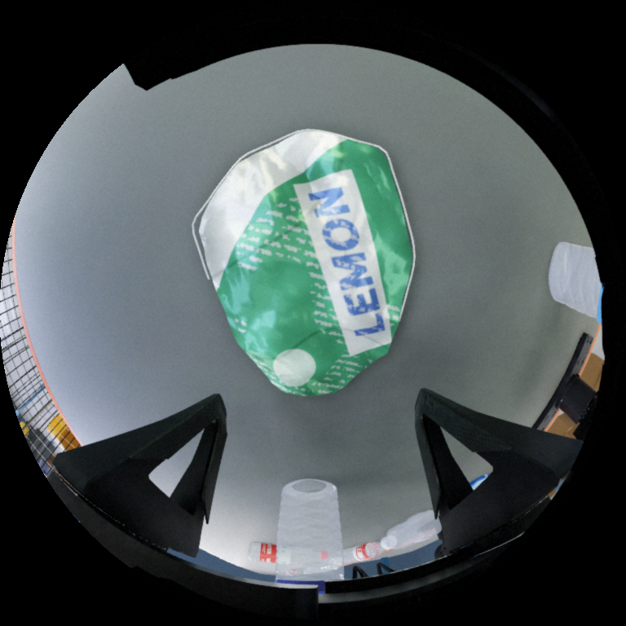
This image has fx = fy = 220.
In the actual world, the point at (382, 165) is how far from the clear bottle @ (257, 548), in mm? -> 758 mm.
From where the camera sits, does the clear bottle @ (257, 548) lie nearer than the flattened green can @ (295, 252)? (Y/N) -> N.
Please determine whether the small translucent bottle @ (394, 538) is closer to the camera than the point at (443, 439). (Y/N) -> N.
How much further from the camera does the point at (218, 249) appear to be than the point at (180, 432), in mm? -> 40 mm.
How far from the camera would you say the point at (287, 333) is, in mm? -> 107 mm.
